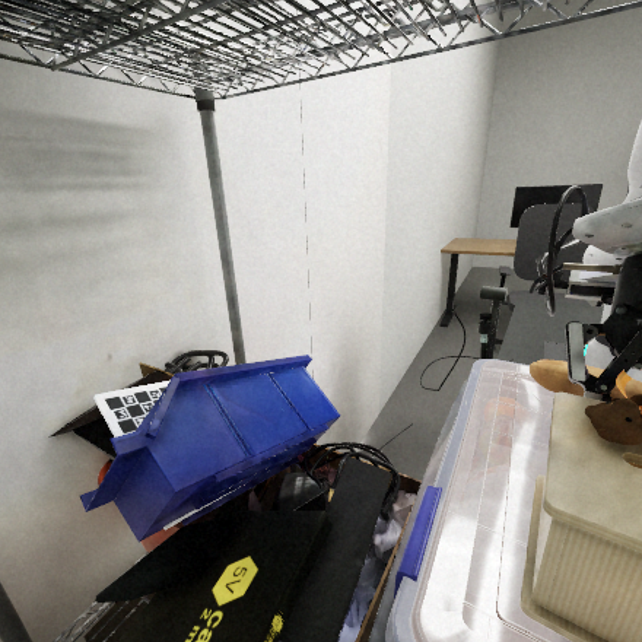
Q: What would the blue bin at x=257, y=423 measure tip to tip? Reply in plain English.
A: Probably 35.0 cm.
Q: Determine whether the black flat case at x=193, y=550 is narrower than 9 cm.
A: yes
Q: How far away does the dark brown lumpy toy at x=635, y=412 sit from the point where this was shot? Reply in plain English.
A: Estimated at 25.0 cm.
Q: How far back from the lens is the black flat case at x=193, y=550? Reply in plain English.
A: About 39.9 cm.
